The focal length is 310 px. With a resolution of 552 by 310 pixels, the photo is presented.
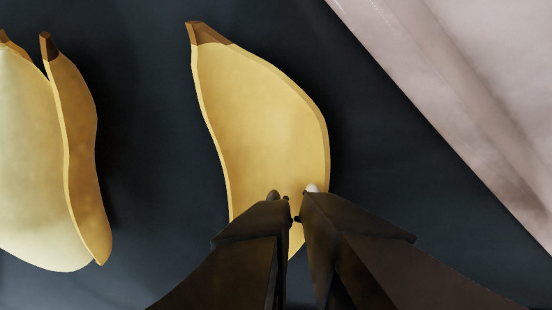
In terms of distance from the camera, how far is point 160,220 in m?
0.124

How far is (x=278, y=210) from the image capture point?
0.075m

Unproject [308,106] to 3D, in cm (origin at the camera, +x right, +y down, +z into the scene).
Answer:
(0.7, -1.1, 6.9)

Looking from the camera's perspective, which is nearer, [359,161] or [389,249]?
[389,249]

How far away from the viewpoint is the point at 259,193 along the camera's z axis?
9.9cm

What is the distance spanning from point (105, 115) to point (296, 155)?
0.060m

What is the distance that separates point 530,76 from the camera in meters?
0.065

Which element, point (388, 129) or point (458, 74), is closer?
point (458, 74)

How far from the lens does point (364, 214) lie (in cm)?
6.6

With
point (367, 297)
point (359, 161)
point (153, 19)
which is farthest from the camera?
point (359, 161)

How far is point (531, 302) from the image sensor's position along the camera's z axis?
12.5 cm

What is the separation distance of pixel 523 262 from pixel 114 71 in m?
0.144

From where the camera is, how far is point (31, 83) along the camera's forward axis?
0.063m

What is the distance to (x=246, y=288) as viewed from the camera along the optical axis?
0.044 meters

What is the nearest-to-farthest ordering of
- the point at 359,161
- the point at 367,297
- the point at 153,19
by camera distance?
the point at 367,297
the point at 153,19
the point at 359,161

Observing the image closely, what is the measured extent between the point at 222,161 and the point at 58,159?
43mm

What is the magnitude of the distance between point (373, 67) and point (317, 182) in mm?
35

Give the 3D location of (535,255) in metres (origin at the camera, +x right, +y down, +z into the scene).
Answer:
(0.085, 0.033, 0.106)

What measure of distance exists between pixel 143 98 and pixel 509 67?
0.291ft

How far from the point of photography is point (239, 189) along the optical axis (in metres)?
0.094

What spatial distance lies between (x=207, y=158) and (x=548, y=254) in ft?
0.378

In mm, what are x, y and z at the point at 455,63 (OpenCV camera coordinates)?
(35, -18, 61)
